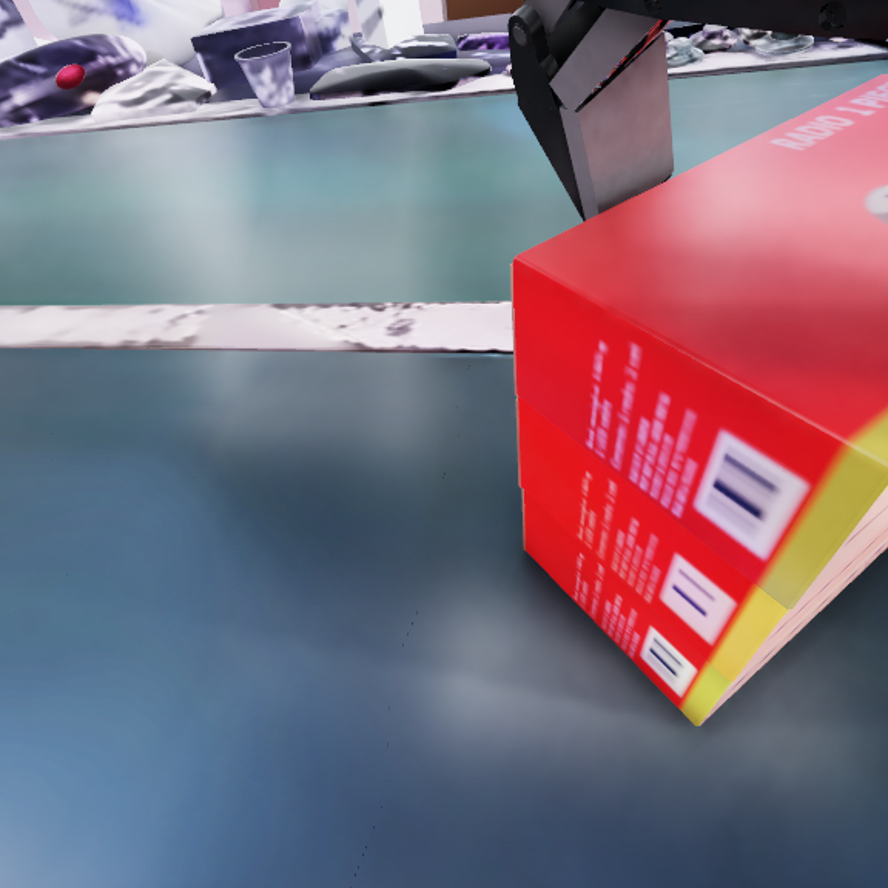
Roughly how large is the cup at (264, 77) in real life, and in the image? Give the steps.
Physical span ≈ 7.7 cm
Opposite edges: (262, 44), (266, 107)
Apparent span = √((266 - 262)² + (107 - 44)²) = 63 px
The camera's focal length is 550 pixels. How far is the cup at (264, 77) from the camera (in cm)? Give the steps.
Depth = focal length · physical span / apparent span = 550 · 7.7 / 63 = 67.2 cm
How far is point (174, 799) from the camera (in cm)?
18.1
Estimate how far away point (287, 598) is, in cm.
22.5
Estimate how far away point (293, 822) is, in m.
0.17
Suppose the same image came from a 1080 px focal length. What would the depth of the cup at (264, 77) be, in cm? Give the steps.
Depth = focal length · physical span / apparent span = 1080 · 7.7 / 63 = 132.0 cm
